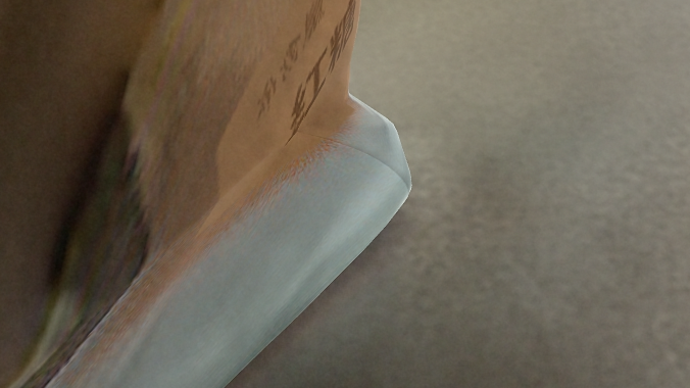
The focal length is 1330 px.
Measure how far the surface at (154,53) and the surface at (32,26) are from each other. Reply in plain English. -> Straight-line distance, the surface at (154,53) to the surface at (32,26): 3.6 cm.
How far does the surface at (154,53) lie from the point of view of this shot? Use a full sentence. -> The estimated depth of the surface at (154,53) from the camera is 27.2 cm.
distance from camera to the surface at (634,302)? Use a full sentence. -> The range from the camera to the surface at (634,302) is 41.3 cm.
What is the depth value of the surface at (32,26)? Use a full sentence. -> In camera coordinates, the surface at (32,26) has a depth of 24.1 cm.
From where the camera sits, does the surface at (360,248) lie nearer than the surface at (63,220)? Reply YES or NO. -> NO
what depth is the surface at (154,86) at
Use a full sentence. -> The surface at (154,86) is at a depth of 27.4 cm.
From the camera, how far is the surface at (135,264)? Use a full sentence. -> The surface at (135,264) sits 27.6 cm from the camera.
